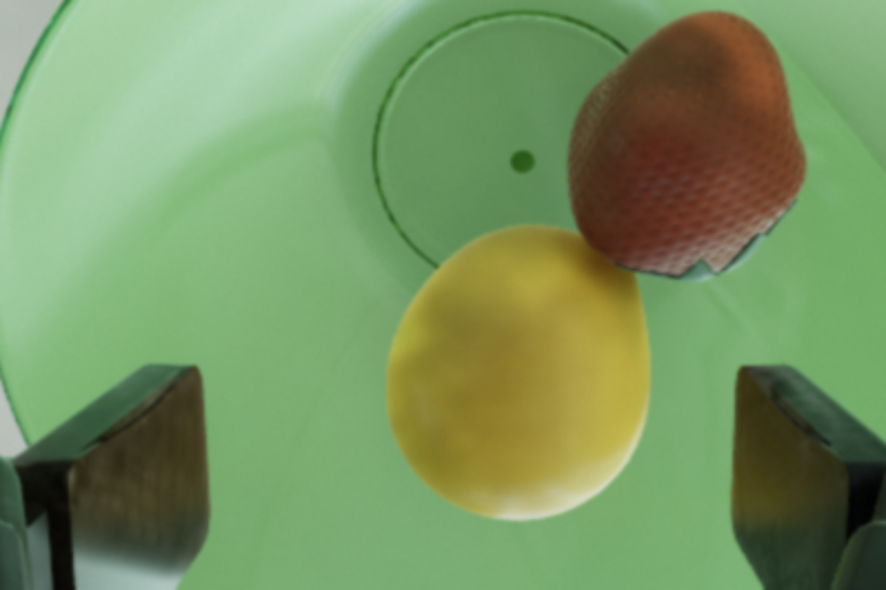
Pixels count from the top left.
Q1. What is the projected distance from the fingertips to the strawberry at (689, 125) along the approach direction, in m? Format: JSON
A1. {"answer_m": 0.044}

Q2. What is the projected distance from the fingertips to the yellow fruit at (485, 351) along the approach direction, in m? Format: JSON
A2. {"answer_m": 0.053}

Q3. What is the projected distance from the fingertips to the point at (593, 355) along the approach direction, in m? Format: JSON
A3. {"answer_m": 0.053}

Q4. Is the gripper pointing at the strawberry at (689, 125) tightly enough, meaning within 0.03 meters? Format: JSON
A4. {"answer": false}

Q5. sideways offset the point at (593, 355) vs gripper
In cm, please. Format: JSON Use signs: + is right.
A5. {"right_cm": 2.1}

